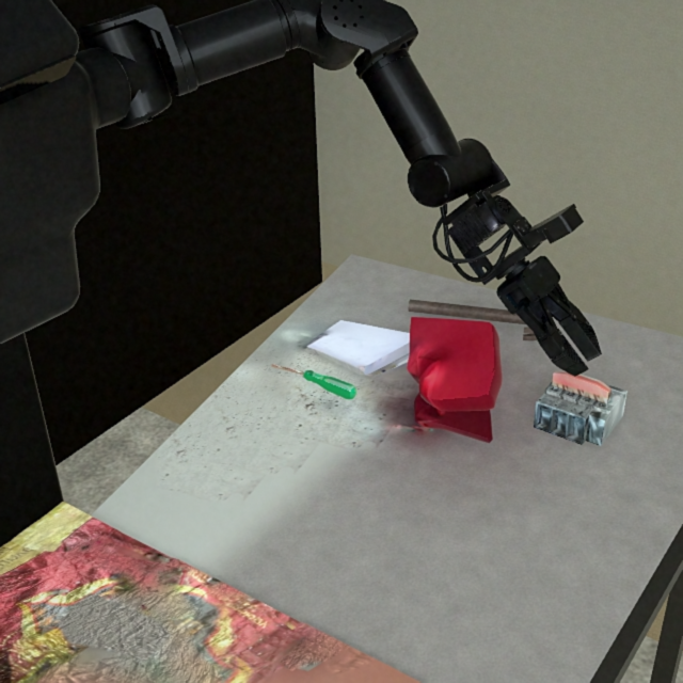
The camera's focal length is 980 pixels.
What's the red angular block's width? Tell me briefly.
Answer: Maybe 15cm.
i need the depth for the grey blocky component
Answer in a sentence.
Answer: That's 144cm.
Range to the white flat slab? Answer in a sentence.
Answer: The camera is 167cm from the white flat slab.
What's the depth of the red angular block in this frame? Answer in a sentence.
Answer: That's 150cm.
